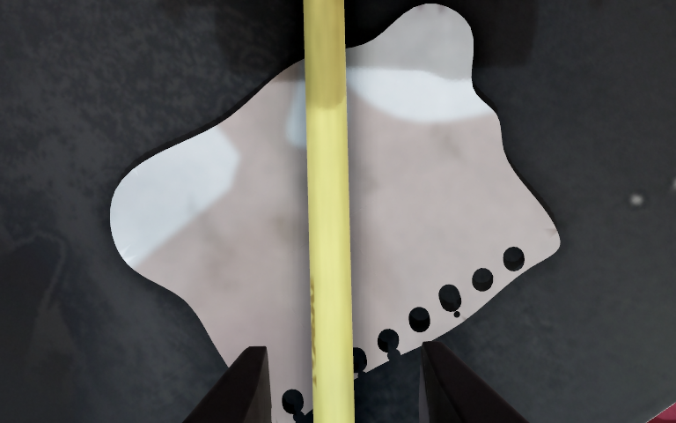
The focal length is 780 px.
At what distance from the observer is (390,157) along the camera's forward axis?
182 mm

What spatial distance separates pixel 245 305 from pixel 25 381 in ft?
0.177

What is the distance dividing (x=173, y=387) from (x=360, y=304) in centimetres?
4.7

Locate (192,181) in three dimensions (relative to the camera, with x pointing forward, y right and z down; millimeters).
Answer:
(181, -34, -7)

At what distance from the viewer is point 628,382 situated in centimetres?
18.4

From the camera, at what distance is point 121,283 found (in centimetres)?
18.2

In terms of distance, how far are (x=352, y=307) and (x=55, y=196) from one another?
0.242ft

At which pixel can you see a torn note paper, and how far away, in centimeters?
(439, 141), 18.2 centimeters

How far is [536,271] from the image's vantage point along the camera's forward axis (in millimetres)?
184

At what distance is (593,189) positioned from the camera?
185 millimetres

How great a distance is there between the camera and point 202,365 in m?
0.182

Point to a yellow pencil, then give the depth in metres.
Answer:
(335, 171), 0.173 metres

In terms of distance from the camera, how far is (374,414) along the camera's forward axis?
0.183m

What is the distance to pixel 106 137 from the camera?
183 mm

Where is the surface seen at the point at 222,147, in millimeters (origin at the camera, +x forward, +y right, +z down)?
(181, -27, -15)

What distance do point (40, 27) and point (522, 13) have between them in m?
0.113
